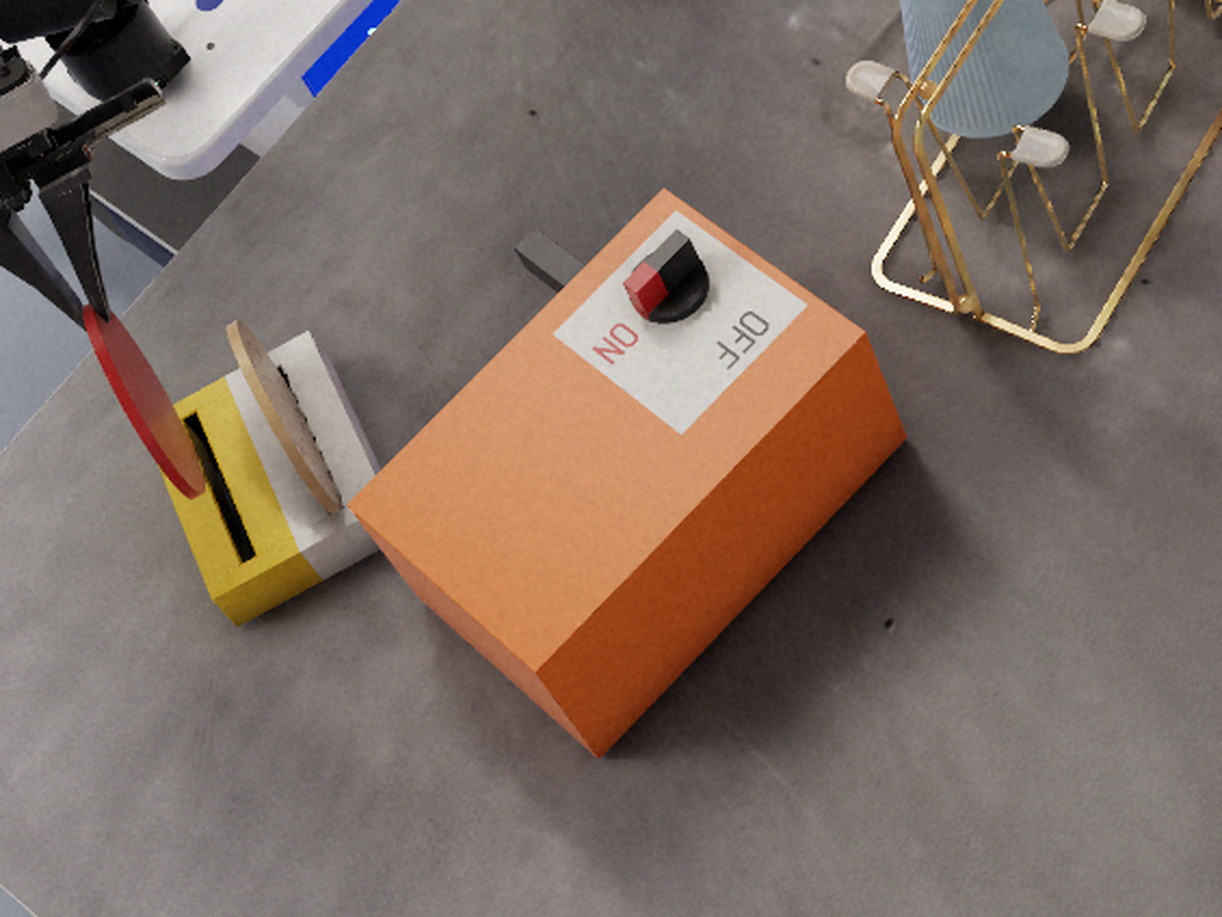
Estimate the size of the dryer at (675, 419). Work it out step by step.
Actual size ≈ 23.4 cm
Endpoints: (465, 640), (802, 287)
Apparent size = √((802 - 465)² + (640 - 287)²) = 488 px
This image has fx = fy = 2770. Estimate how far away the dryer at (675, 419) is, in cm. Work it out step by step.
Depth = focal length · actual size / apparent size = 2770 · 23.4 / 488 = 132.8 cm
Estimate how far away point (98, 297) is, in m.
1.374
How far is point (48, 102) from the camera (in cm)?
127.8
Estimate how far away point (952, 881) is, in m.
1.269
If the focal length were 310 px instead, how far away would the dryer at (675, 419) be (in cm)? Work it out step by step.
Depth = focal length · actual size / apparent size = 310 · 23.4 / 488 = 14.9 cm
